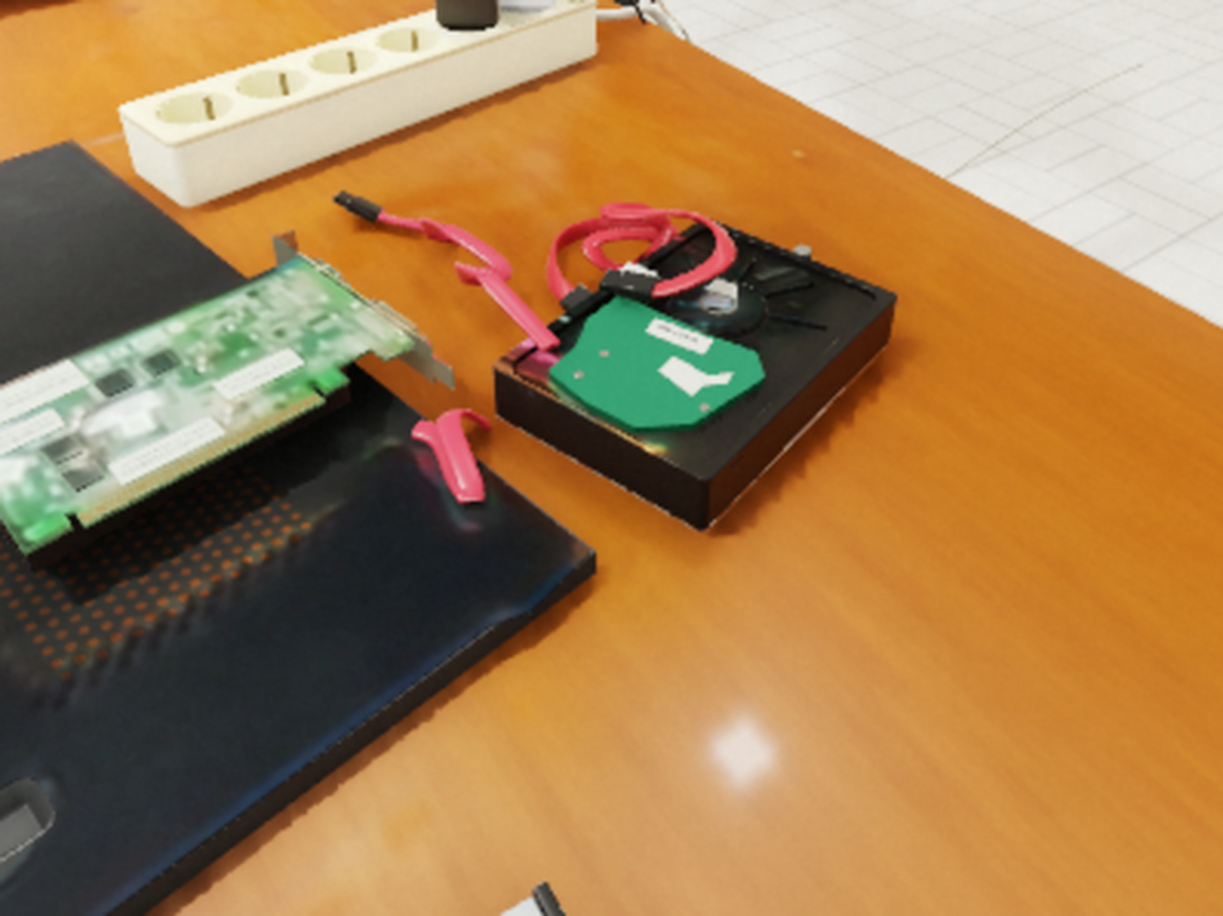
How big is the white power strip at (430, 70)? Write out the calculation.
Physical span ≈ 29.2 cm
Endpoints: (133, 162), (595, 20)
Span in the image = √((595 - 133)² + (162 - 20)²) = 483 px
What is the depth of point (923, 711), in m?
0.336
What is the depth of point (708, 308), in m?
0.460
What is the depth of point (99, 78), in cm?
68.3
